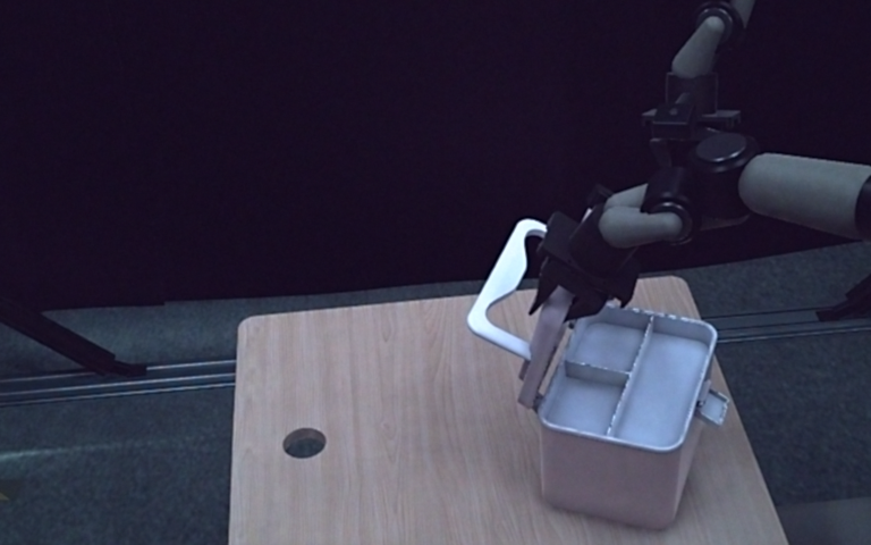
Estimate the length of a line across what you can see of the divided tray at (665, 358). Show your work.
Actual span ≈ 15.9 cm
Opposite edges: (559, 360), (700, 391)
Span in pixels = sqrt((700 - 559)^2 + (391 - 360)^2) = 144 px
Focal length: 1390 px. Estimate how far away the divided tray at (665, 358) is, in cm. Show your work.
Distance from the camera = focal length * actual span / span in pixels = 1390 * 15.9 / 144 = 153.5 cm
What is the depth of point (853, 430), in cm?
248.7
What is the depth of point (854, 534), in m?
2.043
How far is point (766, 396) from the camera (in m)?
2.570
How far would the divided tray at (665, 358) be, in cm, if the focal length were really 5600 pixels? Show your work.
Distance from the camera = focal length * actual span / span in pixels = 5600 * 15.9 / 144 = 618.3 cm
